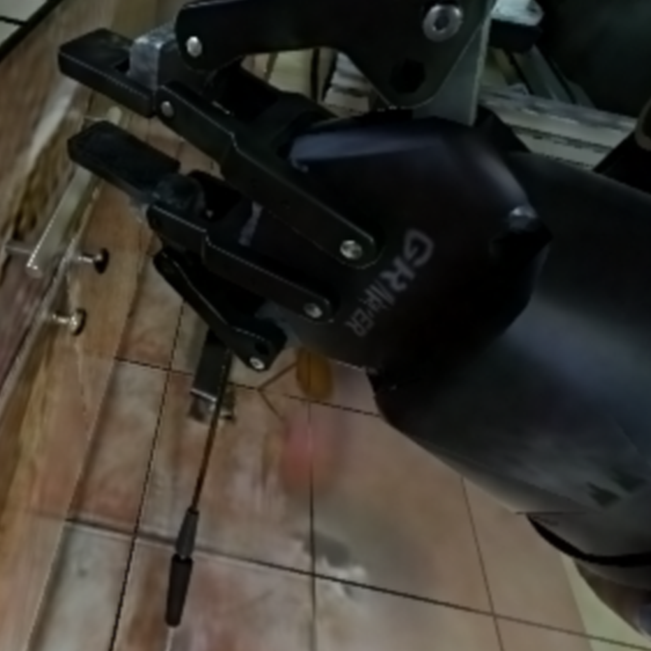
Determine whether the spot at pixel (367, 399) or the spot at pixel (59, 86) is closer to the camera.
=> spot at pixel (59, 86)
What's the depth of the spot at pixel (406, 501) in this frame (millimeters)? Number only.
=> 1141
Report the depth value at the spot at pixel (302, 163). (Unit: millimeters) Number only.
=> 99
What's nearer the camera in this picture, the spot at pixel (195, 174) or the spot at pixel (12, 337)?
=> spot at pixel (195, 174)
How far is it from the spot at pixel (12, 337) over to the spot at pixel (367, 399) (millimeters)? Number only.
=> 1025
I'd like to know the distance between the spot at pixel (195, 174) and the spot at pixel (357, 327). (Unit: millimeters) Number only.
=> 73
How much distance separates the camera from the spot at pixel (357, 327) (millimeters)? Number only.
=> 131
